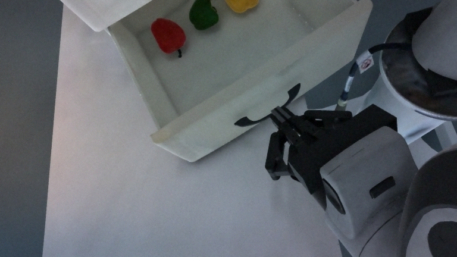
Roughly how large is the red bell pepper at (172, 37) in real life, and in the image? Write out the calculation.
Real size ~ 7.6 cm
Endpoints: (151, 31), (184, 41)
Size in the image = sqrt((184 - 151)**2 + (41 - 31)**2) = 34 px
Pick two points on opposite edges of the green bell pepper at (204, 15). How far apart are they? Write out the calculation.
Real size ~ 6.4 cm
Endpoints: (189, 15), (218, 15)
Size in the image = 218 - 189 = 29 px
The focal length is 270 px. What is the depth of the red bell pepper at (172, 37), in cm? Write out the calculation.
Distance = focal length * real size / size in the image = 270 * 7.6 / 34 = 60.4 cm
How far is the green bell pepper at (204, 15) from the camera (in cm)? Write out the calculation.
Distance = focal length * real size / size in the image = 270 * 6.4 / 29 = 59.6 cm
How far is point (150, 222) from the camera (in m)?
0.54
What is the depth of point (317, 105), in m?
1.29
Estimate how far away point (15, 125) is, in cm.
169.1
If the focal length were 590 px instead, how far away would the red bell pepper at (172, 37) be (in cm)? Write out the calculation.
Distance = focal length * real size / size in the image = 590 * 7.6 / 34 = 131.9 cm
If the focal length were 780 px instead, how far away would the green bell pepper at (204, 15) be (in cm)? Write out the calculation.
Distance = focal length * real size / size in the image = 780 * 6.4 / 29 = 172.1 cm
